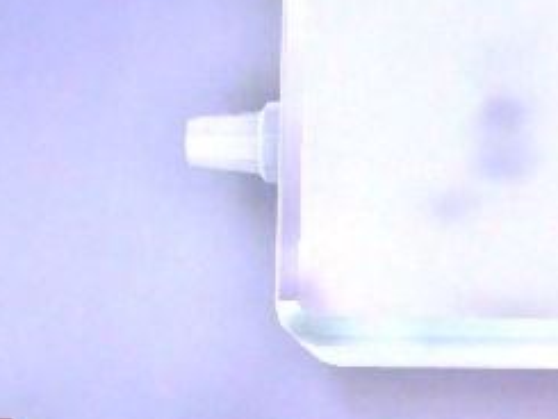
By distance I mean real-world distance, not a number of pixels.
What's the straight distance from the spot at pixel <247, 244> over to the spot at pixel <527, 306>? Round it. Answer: 4 centimetres.
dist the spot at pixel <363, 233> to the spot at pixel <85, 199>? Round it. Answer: 4 centimetres.
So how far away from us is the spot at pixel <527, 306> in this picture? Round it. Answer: 15 centimetres.
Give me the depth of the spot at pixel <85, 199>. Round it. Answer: 18 centimetres.
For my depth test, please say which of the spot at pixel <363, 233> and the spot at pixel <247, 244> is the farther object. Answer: The spot at pixel <247, 244>.
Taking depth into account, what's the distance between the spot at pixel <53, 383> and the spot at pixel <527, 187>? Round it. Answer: 5 centimetres.
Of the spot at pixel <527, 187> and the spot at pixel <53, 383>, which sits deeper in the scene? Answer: The spot at pixel <53, 383>.
